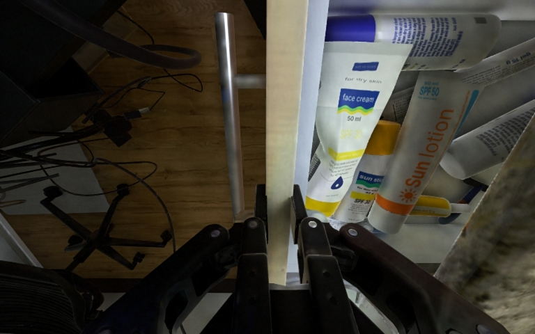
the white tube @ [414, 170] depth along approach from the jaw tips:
0.04 meters
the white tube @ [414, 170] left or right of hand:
right
